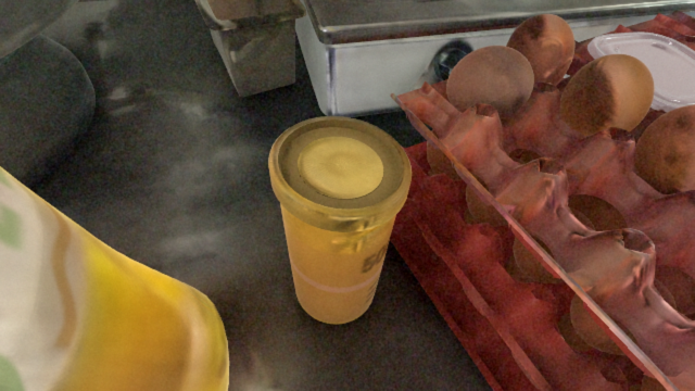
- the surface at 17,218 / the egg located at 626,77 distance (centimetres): 27
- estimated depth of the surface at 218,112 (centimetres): 43
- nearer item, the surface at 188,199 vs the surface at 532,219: surface at 532,219
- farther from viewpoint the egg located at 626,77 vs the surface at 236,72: surface at 236,72
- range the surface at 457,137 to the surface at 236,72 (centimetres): 29
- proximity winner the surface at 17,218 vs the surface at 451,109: surface at 17,218
